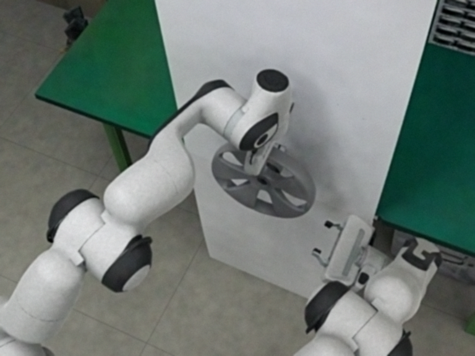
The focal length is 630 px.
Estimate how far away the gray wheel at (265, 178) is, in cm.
162.9
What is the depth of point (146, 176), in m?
1.14
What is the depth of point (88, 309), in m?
2.59
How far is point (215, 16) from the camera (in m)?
1.43
